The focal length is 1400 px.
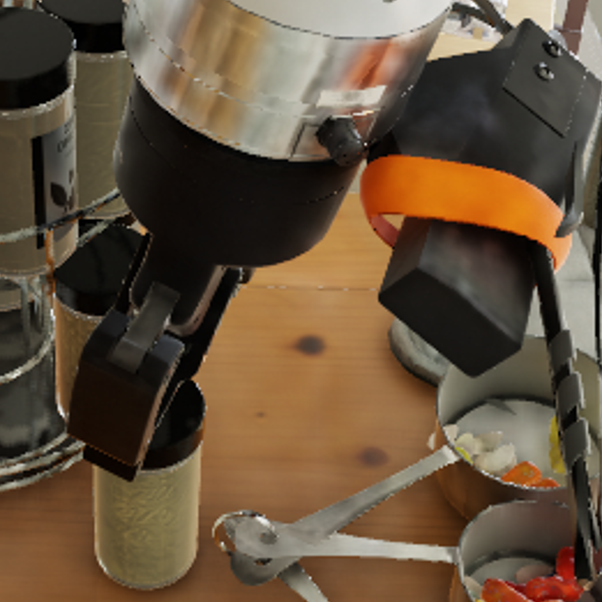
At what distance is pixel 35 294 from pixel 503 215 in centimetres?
32.0

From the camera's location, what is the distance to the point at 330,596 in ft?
1.957

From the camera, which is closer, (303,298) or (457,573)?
(457,573)

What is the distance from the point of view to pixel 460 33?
46.22 inches

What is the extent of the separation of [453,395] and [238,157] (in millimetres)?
281

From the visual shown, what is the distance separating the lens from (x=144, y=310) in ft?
1.455

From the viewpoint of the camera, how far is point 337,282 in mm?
741

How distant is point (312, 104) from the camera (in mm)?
380

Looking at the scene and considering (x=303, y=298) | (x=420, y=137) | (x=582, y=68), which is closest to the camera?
(x=420, y=137)

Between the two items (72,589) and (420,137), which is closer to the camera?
(420,137)

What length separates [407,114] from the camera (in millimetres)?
420

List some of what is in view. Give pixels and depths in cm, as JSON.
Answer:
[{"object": "glass jar", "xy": [130, 522], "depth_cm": 55.9}, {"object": "steel measuring cup", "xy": [524, 524], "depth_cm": 60.9}]

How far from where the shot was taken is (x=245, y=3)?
356 mm

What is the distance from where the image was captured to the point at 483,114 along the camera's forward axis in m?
0.423

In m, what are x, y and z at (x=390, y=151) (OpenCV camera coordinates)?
(0.027, -0.044, 0.413)

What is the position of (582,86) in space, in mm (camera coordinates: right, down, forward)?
(93, -71, 463)

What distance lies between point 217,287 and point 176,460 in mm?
97

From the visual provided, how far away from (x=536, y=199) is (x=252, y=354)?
316mm
